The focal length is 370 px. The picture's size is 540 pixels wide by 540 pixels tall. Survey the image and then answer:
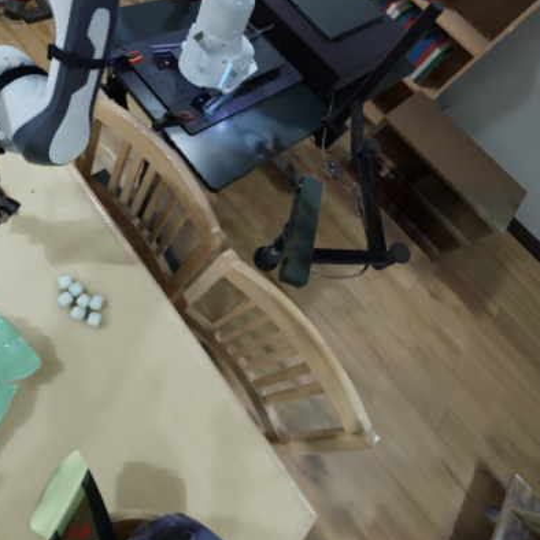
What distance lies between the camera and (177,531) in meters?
0.540

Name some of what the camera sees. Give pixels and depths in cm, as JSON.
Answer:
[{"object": "chair", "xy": [254, 284], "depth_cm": 77.8}]

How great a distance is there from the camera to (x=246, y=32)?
3.156ft

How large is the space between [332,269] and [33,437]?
1527 mm

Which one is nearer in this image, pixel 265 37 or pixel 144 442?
pixel 144 442

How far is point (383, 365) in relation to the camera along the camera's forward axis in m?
1.902

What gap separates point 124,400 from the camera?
27.80 inches

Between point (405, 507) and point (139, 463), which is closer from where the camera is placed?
point (139, 463)

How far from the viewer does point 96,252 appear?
0.752 m

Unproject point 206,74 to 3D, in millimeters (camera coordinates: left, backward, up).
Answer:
(155, -812, 480)

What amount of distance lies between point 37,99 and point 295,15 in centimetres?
91.9

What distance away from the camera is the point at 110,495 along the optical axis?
66.3cm

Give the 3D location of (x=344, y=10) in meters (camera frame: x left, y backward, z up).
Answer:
(-0.246, -1.093, 0.853)

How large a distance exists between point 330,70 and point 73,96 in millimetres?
825

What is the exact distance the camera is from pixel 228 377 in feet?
5.168

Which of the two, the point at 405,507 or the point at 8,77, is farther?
the point at 405,507

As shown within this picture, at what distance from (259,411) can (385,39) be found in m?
1.221

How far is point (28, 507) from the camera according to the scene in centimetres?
61.2
